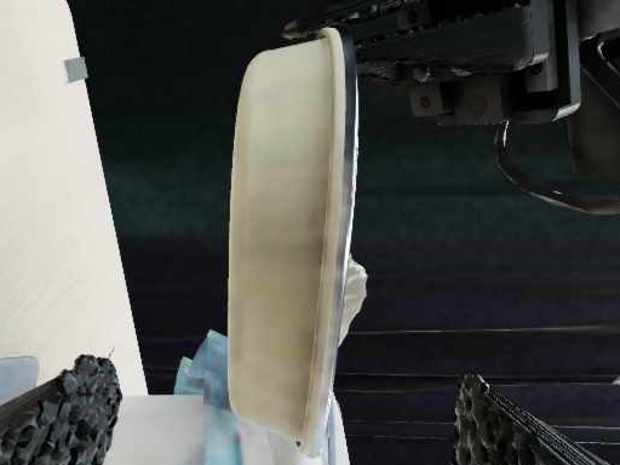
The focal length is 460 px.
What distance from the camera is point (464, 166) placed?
4.814ft

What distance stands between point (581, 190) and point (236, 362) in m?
1.57

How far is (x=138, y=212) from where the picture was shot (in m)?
1.49

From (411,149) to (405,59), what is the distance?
4.455ft

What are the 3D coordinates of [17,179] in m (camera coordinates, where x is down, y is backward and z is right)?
(-0.042, -0.346, -0.233)

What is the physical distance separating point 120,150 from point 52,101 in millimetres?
1187

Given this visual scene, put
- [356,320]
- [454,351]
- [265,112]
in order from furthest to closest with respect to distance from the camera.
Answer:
[454,351] > [356,320] > [265,112]

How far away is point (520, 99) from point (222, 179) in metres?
1.35

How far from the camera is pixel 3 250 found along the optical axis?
32.8cm

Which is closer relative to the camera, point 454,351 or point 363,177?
point 363,177

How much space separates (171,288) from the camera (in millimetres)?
1624

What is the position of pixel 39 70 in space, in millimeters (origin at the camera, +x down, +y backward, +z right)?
(-140, -375, -234)

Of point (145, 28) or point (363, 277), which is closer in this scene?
point (363, 277)

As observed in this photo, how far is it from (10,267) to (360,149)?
1.25 meters

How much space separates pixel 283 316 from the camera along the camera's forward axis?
118 mm

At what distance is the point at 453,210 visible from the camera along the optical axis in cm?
147.1

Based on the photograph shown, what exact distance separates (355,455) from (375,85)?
1.26 m

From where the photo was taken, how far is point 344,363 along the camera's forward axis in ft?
6.10

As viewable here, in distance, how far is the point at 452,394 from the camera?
1.80 meters

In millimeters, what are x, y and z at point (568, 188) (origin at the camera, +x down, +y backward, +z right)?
(-134, -1459, 775)

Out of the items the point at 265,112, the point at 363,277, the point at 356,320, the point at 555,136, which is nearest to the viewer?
the point at 265,112

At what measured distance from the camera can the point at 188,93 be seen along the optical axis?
148.9 centimetres
